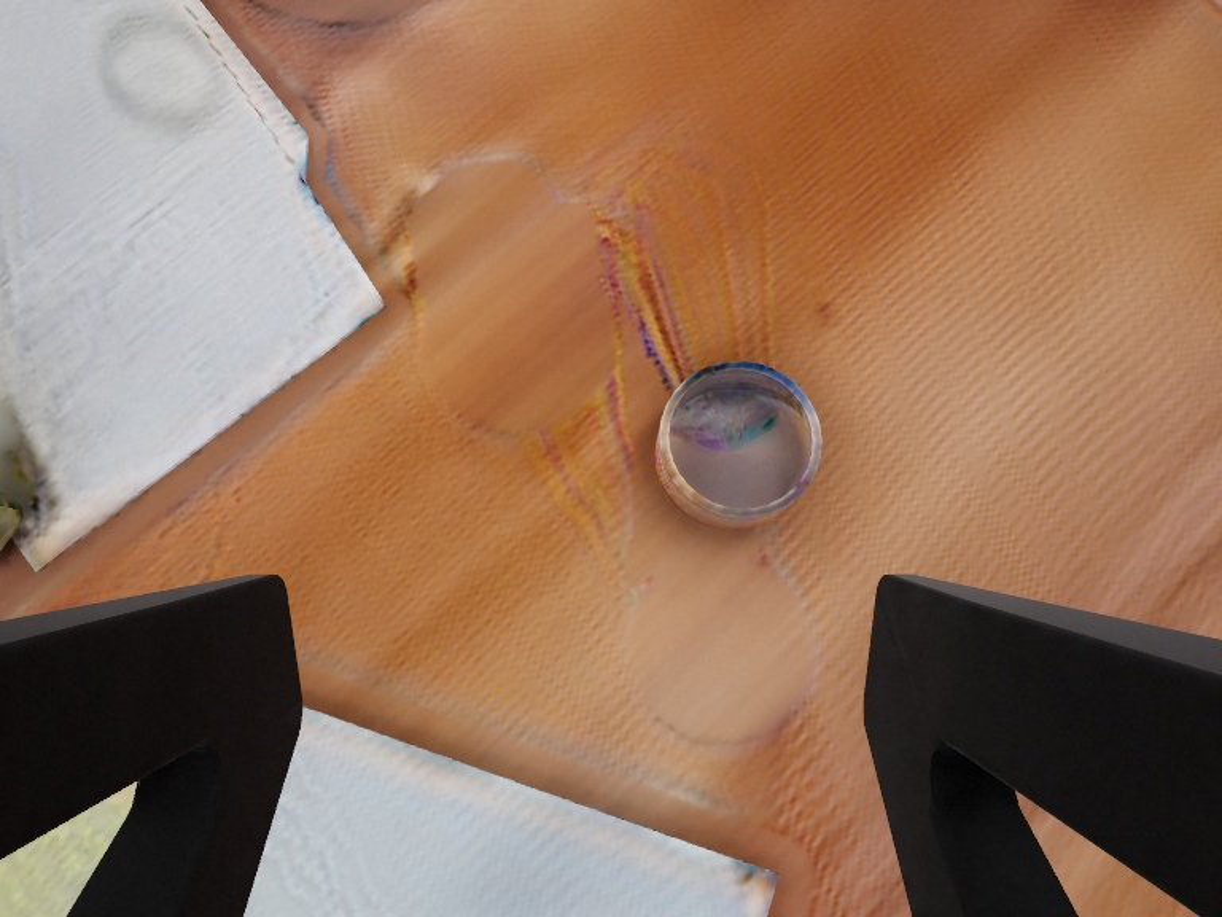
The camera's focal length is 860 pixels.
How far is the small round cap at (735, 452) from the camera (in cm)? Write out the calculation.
Real span ≈ 2.8 cm
Edge pixels: (711, 526), (765, 366)
Span in pixels = sqrt((765 - 711)^2 + (526 - 366)^2) = 169 px
Depth = focal length * real span / span in pixels = 860 * 2.8 / 169 = 14.2 cm
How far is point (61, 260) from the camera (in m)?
0.158
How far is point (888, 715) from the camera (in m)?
0.067
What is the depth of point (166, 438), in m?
0.151
